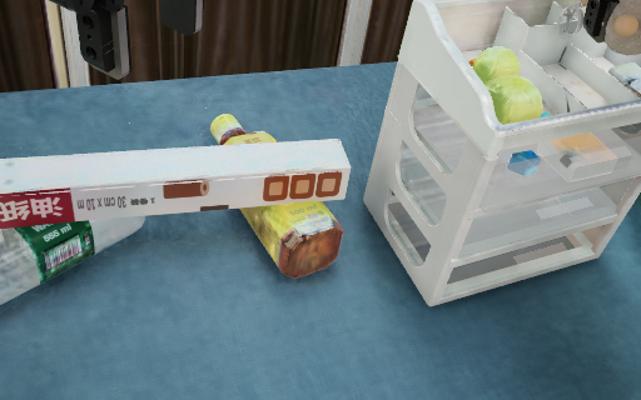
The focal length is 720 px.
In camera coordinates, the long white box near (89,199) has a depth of 61 cm.
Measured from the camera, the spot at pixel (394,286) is 70 cm away.
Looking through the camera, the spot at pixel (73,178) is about 61 cm away.
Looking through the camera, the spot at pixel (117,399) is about 58 cm away.
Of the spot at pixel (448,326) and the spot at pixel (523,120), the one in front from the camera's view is the spot at pixel (523,120).
